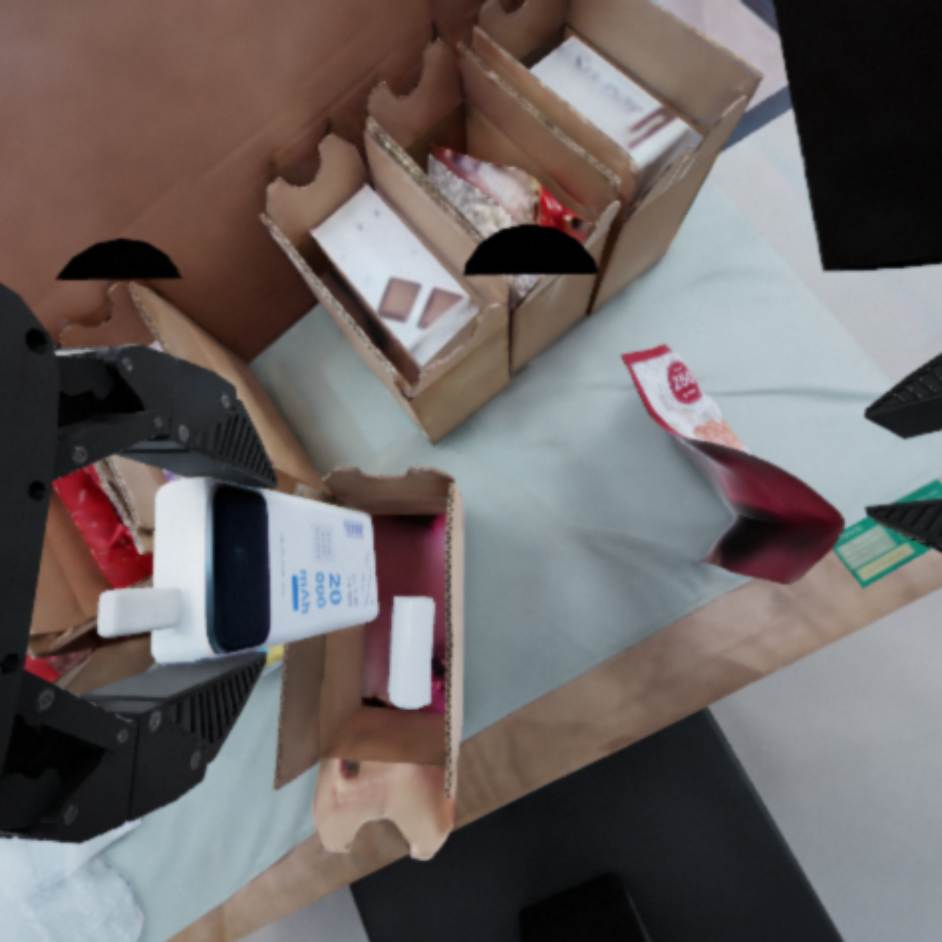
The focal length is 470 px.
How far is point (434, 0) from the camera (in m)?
0.42
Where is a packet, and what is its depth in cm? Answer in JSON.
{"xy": [774, 537], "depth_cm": 37.8}
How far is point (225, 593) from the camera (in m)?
0.17
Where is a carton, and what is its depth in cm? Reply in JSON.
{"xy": [499, 120], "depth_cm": 42.7}
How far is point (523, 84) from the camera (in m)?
0.39
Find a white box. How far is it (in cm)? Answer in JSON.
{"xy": [426, 322], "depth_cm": 40.9}
